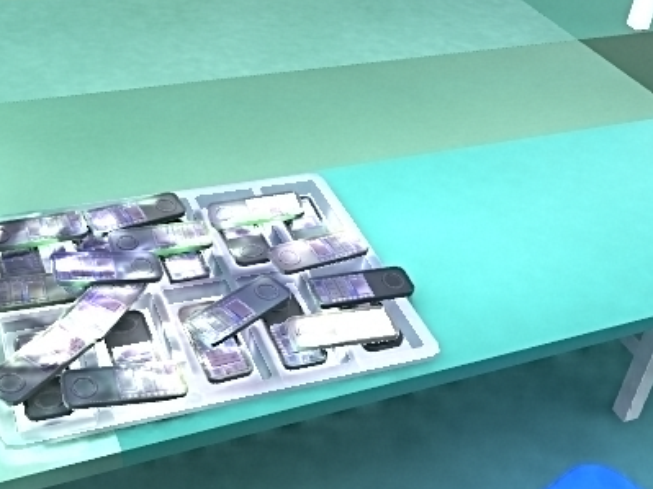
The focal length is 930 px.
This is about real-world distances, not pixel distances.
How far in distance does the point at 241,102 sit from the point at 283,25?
0.289 meters

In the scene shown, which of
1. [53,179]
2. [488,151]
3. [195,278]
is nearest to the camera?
[195,278]

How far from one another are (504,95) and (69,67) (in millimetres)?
667

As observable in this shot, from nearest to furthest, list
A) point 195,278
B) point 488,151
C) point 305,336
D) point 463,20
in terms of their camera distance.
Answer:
1. point 305,336
2. point 195,278
3. point 488,151
4. point 463,20

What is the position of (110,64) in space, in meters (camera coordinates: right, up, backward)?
(-0.328, 0.273, -1.407)

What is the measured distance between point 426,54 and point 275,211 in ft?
1.892

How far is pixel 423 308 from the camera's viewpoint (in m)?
1.018

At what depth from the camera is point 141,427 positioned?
0.842 meters

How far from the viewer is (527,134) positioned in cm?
135.7

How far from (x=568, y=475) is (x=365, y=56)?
0.731m

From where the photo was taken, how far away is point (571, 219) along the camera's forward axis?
46.78 inches

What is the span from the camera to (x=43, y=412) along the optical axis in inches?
32.75

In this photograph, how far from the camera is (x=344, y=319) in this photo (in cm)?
94.9

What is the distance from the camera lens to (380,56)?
1.522 metres

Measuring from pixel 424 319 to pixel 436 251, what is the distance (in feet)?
0.422

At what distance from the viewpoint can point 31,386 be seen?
83.5 cm

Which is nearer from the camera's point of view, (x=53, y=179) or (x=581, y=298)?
(x=581, y=298)

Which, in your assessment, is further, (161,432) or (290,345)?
(290,345)

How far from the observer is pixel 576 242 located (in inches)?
45.21

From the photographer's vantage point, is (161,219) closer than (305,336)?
No

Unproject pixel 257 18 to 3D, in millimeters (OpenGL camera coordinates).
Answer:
(-118, 388, -1594)

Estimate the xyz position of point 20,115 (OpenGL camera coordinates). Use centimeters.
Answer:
(-41.8, 17.7, -126.2)

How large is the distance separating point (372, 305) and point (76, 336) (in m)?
0.311
